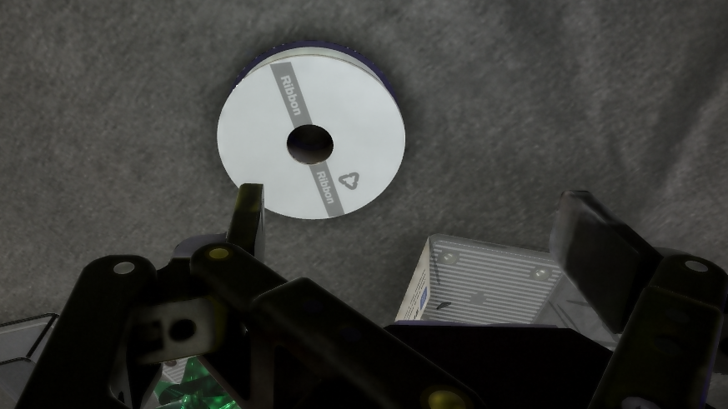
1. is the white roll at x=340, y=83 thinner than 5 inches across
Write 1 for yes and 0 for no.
1
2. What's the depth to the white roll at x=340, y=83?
~8.6 inches.
